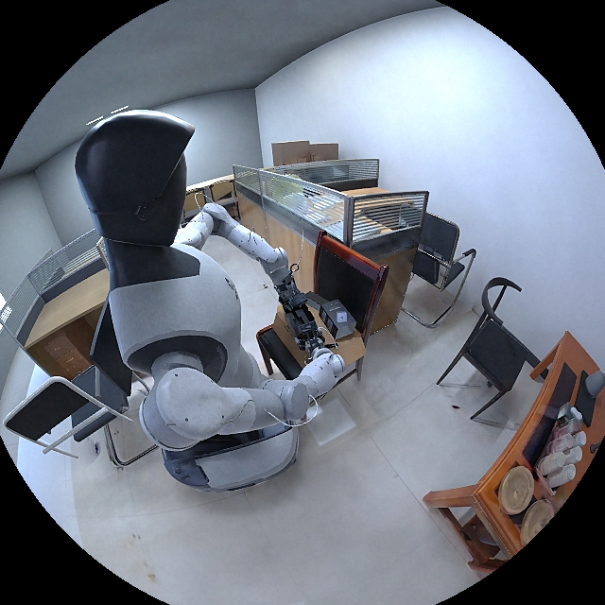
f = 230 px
Prompt: Find the depth of the wooden chair seen at (346, 265). Give it in centimetres. Round it. Spell it out.
Response: One hundred one centimetres

Prompt: How far is pixel (135, 345) from me, looking through this camera? Give it in centimetres. Round it. Spell it out.
Response: Twenty-nine centimetres

Prompt: Out of pixel (198, 469) and pixel (128, 285), which is closer in?
Response: Pixel (128, 285)

Prompt: I need the actual distance from the wooden chair seen at (346, 265) to pixel (146, 283), not the on-screen one. Give it in centimetres. Round it. Spell it out.
Response: Eighty-four centimetres

Prompt: Now find how far pixel (387, 269) is from the dark printed retail box seen at (336, 326). Give it in centimetres. Round it. Spell it out.
Response: Thirty-four centimetres

Prompt: Please tell me the depth of the dark printed retail box seen at (336, 326) as seen from the camera. Give it in centimetres. Round it. Spell it out.
Response: One hundred one centimetres

Prompt: How much distance separates the camera from pixel (366, 296)? Give it in centimetres. Round it. Spell it out.
Response: Ninety-seven centimetres

Prompt: How long would a straight line from pixel (198, 469) to pixel (135, 345) be? Give it in centimetres. Round it. Spell it out.
Response: Eighty-two centimetres

